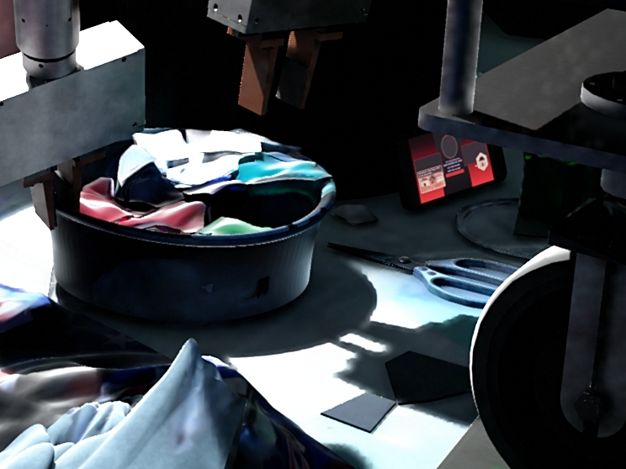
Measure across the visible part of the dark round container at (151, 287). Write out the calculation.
Real size ≈ 21.7 cm
Edges: (54, 268), (313, 246)
Apparent size = sqrt((313 - 54)^2 + (268 - 246)^2) = 260 px
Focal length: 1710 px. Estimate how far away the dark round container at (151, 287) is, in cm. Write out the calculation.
Distance from the camera = focal length * real size / apparent size = 1710 * 21.7 / 260 = 142.7 cm
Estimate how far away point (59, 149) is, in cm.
132.9
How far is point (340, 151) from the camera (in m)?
1.660
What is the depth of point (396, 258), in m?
1.535
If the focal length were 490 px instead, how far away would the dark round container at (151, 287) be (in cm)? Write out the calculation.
Distance from the camera = focal length * real size / apparent size = 490 * 21.7 / 260 = 40.9 cm
